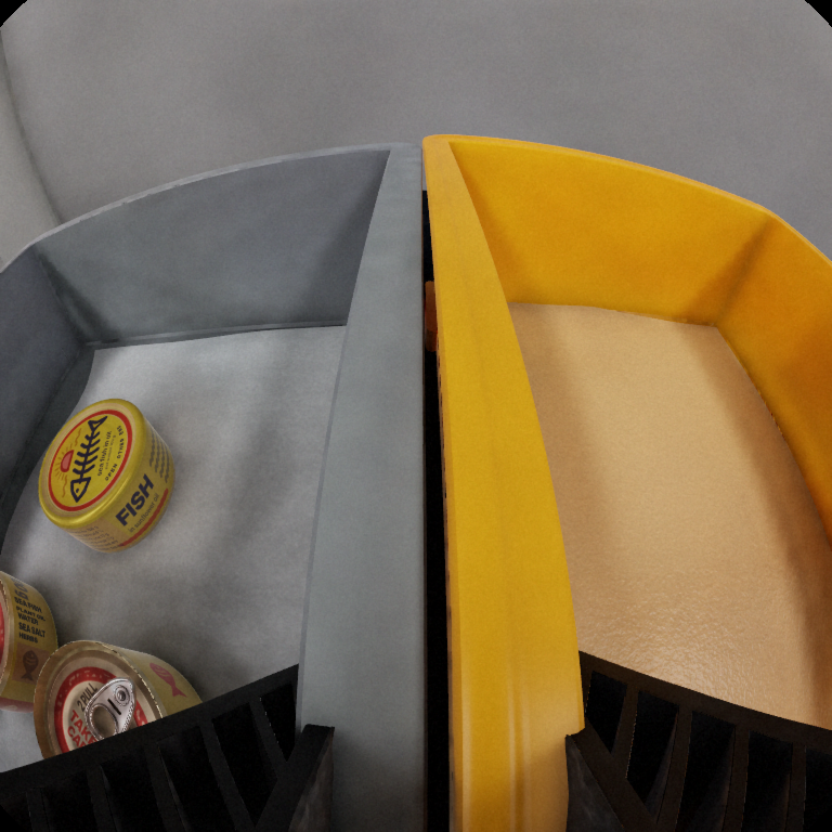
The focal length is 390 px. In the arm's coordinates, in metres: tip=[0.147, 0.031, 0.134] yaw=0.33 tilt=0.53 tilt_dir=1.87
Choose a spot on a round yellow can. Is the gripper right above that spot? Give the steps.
Round yellow can: at (126, 480)
Spot straight below the gripper: (420, 677)
Gap right in the image ≈ -0.126 m
Gap up in the image ≈ 0.063 m
Image right, in the arm's axes = (cos(yaw), sin(yaw)) = (cos(0.33), sin(0.33)) = (0.946, 0.324)
Image up, in the arm's axes = (-sin(yaw), cos(yaw)) = (-0.324, 0.946)
Move = gap right × image right + gap up × image up = -0.126 × (0.946, 0.324) + 0.063 × (-0.324, 0.946) = (-0.140, 0.019) m
New position = tip + move = (0.147, 0.031) + (-0.140, 0.019) = (0.007, 0.050) m
Length of the move = √((-0.140)² + 0.019²) = 0.141 m
Lined up (within 0.02 m)? 0.141 ≥ 0.02, so no
